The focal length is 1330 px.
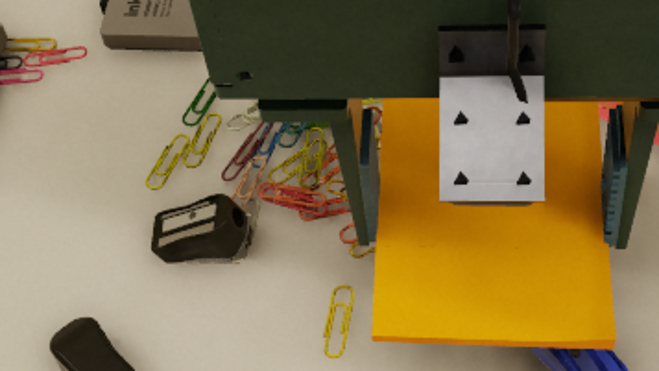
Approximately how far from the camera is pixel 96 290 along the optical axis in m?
0.510

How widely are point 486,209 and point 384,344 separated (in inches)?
2.75

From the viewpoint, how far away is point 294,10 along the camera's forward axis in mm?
340

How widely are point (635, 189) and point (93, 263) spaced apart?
21.6 centimetres

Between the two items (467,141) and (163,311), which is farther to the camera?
(163,311)

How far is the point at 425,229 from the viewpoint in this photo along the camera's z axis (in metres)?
0.445

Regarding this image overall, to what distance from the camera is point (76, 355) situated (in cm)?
47.5

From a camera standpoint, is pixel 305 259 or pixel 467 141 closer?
pixel 467 141

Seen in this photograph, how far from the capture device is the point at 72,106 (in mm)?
565

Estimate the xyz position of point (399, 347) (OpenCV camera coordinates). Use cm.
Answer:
(2.5, 5.9, 48.4)

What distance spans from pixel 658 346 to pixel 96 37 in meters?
0.274

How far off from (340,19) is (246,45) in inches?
1.10

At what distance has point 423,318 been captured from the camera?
0.427m

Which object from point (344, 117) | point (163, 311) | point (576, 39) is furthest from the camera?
point (163, 311)

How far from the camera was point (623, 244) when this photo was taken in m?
0.439

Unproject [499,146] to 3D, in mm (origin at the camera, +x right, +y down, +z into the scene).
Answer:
(44, -10, 348)

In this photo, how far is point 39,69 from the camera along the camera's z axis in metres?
0.579

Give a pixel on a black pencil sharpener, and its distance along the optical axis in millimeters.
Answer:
[216, 237], 497 millimeters
